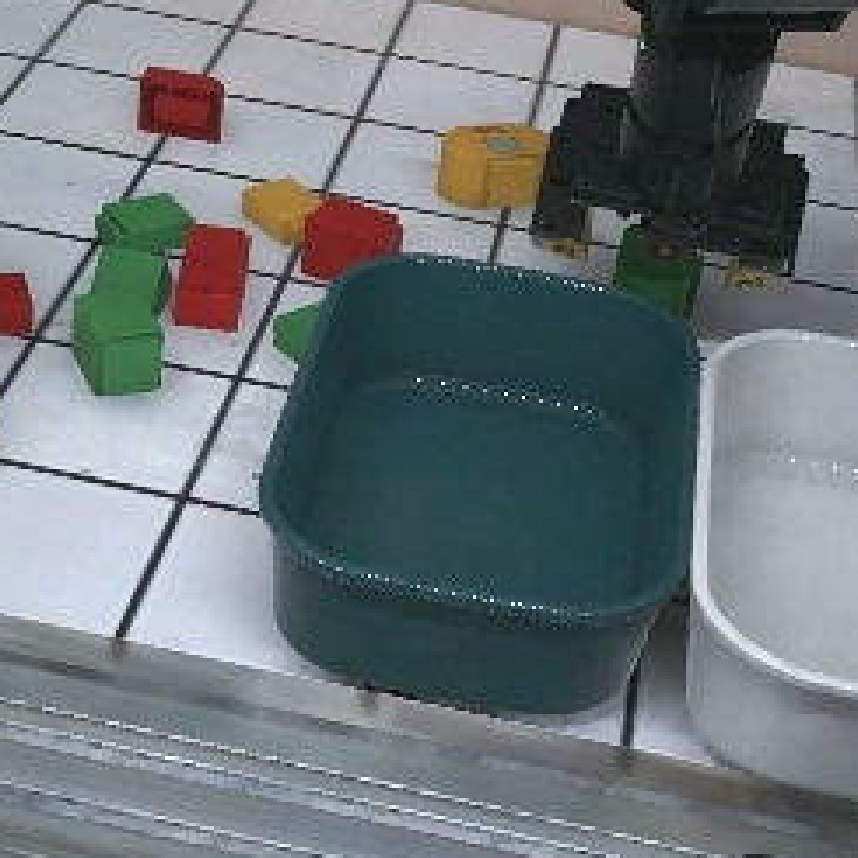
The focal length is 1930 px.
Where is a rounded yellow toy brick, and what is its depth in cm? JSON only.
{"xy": [520, 152], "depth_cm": 105.5}
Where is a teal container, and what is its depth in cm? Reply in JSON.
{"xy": [460, 407], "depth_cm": 89.6}
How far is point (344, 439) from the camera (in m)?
0.87
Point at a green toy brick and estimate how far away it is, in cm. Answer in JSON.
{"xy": [103, 330], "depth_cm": 86.8}
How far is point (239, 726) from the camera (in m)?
0.75
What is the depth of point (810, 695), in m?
0.68
